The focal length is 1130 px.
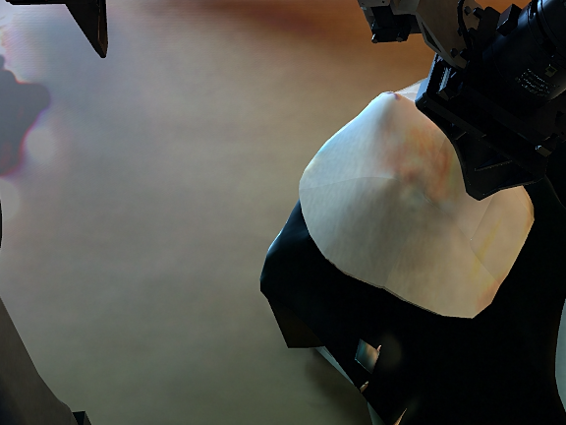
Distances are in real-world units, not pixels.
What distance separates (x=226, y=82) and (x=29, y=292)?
359 mm

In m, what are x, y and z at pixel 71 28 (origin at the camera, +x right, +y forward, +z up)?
(-0.267, 1.437, 0.233)

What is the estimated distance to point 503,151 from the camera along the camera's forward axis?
0.730m

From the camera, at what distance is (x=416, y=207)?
81.4 centimetres

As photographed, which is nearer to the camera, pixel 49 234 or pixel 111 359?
pixel 111 359

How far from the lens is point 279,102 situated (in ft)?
4.124

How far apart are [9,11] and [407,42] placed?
21.15 inches

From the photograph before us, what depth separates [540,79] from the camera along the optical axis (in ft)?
2.274

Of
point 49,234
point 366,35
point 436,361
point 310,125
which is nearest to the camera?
point 436,361

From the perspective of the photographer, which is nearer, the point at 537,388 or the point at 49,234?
the point at 537,388

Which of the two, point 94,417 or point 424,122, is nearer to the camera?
point 424,122

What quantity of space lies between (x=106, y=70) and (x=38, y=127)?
12.0cm

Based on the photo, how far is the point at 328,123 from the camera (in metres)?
1.217

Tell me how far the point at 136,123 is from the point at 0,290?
0.877ft

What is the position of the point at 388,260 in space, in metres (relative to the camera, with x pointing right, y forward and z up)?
(0.076, 0.808, -0.034)

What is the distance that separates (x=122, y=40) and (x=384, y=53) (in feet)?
1.086

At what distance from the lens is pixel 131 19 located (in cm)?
143.4

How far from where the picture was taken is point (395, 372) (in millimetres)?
838

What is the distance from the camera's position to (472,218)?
0.837m

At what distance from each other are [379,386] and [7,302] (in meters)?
0.415

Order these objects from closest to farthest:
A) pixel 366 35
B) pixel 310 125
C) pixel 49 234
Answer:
pixel 49 234, pixel 310 125, pixel 366 35

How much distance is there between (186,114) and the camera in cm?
126.5

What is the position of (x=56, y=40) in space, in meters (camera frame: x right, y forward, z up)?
(-0.282, 1.419, 0.214)
